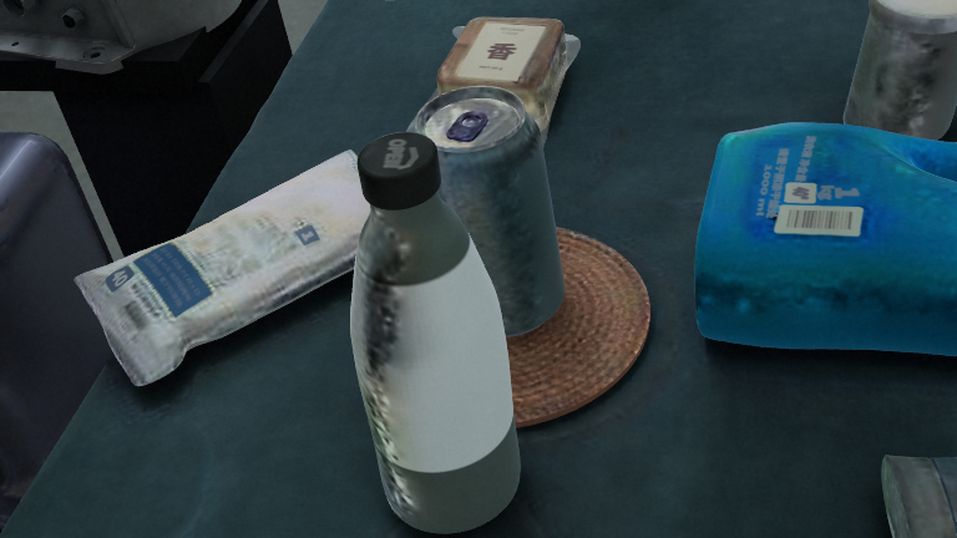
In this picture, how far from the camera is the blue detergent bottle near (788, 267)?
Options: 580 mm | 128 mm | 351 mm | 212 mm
580 mm

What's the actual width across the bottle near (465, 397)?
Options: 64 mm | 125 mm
64 mm

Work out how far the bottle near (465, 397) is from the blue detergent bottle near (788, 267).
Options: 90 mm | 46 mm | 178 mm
178 mm

